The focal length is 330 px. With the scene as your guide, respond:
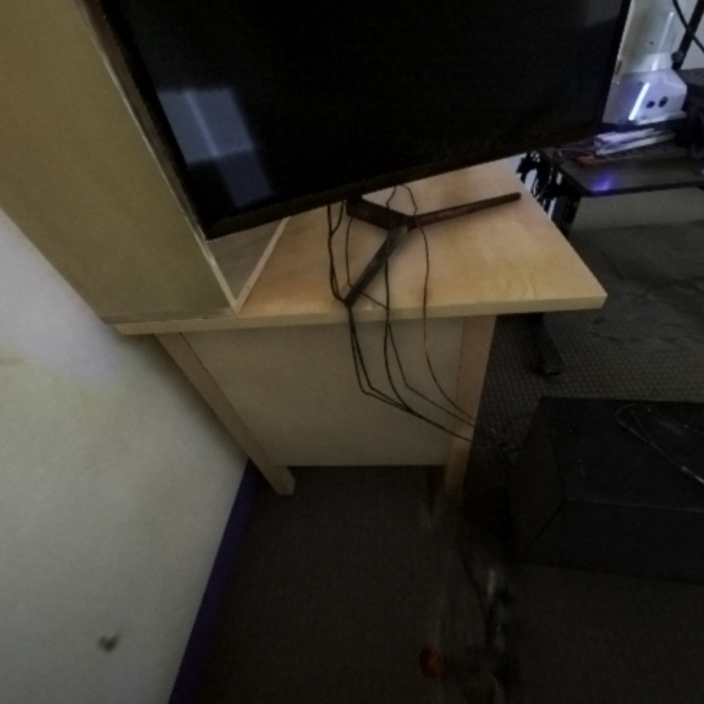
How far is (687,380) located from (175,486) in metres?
1.738

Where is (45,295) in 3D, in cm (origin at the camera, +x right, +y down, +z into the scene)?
(-47.0, -8.7, 55.6)

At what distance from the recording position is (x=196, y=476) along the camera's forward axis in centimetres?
87.5

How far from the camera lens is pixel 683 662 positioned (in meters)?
0.673

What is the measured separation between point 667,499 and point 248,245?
90.5cm

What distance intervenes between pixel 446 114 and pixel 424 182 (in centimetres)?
39.2

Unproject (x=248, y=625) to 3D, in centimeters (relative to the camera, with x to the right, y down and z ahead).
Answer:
(-26.2, 73.0, 88.5)

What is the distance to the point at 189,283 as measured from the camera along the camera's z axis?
0.537 m

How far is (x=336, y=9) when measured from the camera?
40.5 cm

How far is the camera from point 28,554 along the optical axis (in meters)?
0.505

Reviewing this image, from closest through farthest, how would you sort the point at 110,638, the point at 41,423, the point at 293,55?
the point at 293,55 < the point at 41,423 < the point at 110,638

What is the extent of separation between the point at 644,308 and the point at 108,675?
215.0 centimetres

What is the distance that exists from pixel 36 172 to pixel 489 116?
643 mm

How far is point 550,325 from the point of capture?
4.859 feet

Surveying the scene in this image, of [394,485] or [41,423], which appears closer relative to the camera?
[41,423]

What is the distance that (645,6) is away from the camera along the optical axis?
74.7 centimetres

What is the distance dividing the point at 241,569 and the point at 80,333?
2.581 ft

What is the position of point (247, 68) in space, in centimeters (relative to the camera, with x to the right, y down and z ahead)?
(-11.2, -31.9, 39.3)

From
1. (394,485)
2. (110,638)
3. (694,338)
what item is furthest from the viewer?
(694,338)

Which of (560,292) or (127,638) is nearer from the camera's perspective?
(560,292)

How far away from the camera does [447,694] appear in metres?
0.717

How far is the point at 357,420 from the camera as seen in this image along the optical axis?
0.779 metres

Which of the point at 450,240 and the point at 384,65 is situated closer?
the point at 384,65
